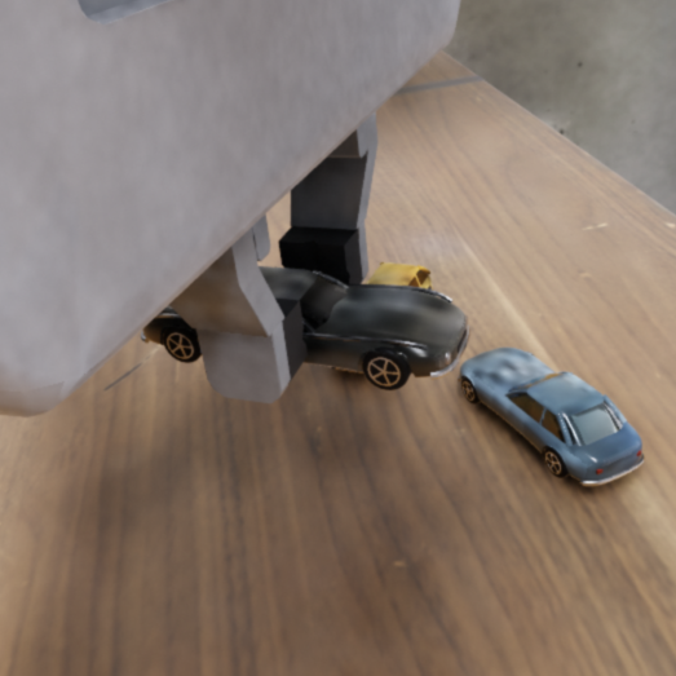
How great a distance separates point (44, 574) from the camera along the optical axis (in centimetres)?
24.5

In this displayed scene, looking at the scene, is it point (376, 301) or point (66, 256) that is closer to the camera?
point (66, 256)

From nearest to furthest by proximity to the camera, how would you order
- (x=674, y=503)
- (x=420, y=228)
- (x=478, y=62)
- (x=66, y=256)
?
(x=66, y=256)
(x=674, y=503)
(x=420, y=228)
(x=478, y=62)

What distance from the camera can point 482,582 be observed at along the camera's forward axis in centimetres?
22.7

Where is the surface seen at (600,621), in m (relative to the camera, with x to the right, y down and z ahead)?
(0.067, 0.073, 0.213)

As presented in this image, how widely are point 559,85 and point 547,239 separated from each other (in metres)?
0.595

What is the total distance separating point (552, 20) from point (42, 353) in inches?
36.16

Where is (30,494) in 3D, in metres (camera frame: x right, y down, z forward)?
(-0.107, 0.054, 0.278)

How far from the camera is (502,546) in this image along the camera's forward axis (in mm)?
237

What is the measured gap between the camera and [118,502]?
0.270m

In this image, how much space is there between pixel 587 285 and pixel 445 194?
0.438 ft

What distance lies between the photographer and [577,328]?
0.332 meters

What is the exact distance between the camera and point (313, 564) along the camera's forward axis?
0.783 feet

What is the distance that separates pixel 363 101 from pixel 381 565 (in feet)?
0.441

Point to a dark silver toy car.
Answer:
(375, 344)

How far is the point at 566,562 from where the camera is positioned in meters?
0.230

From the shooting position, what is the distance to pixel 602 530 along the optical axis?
0.239m

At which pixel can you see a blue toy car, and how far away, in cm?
(570,406), 25.7 cm

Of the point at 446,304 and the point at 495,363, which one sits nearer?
the point at 446,304
